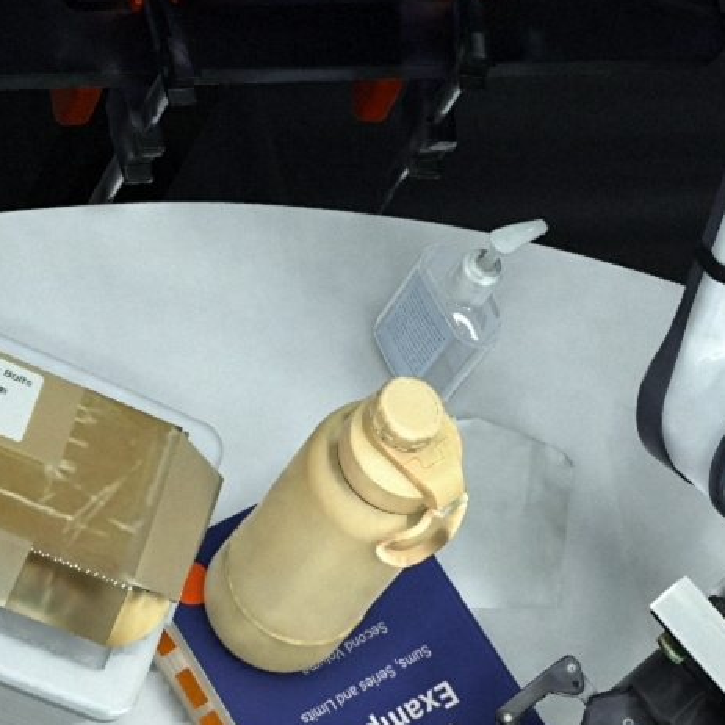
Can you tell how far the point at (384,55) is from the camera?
2.15 meters
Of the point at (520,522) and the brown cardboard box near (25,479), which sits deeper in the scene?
the point at (520,522)
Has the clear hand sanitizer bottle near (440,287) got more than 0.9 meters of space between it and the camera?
yes
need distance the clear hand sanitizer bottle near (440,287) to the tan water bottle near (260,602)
0.27 meters
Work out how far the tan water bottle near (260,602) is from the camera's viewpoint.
1.98 meters
